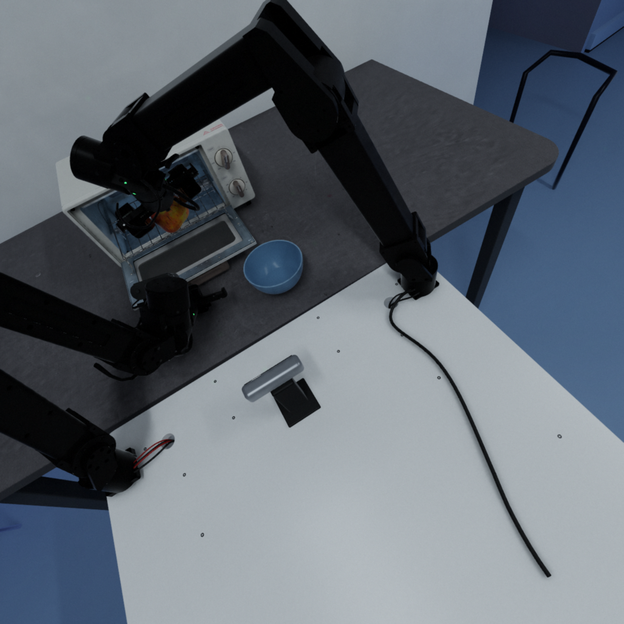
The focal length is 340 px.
Can you tell how far the spot at x=263, y=353 is from the camera? Report lengths in metres.
Answer: 0.624 meters
Can you tell how far the spot at x=468, y=595 is from the camera? Report lengths in metres.
Answer: 0.400 meters
Can you tell how far the blue bowl near x=280, y=261 is from the camera? Report lengths in metres.
Answer: 0.721 meters
Can you tell how far the spot at x=401, y=308 is from the camera? Report lengths in metres.
Answer: 0.608 meters
Can you tell how far the spot at x=249, y=228 is from the camera? Report lengths in metres.
Answer: 0.818 meters
Can you tell how far the spot at x=566, y=164 is from the camera? Report lengths in metres.
Answer: 1.553 meters
Could you work out the distance between the blue bowl near x=280, y=261 and the spot at x=468, y=595? Report lengths in metres.
Answer: 0.599 meters
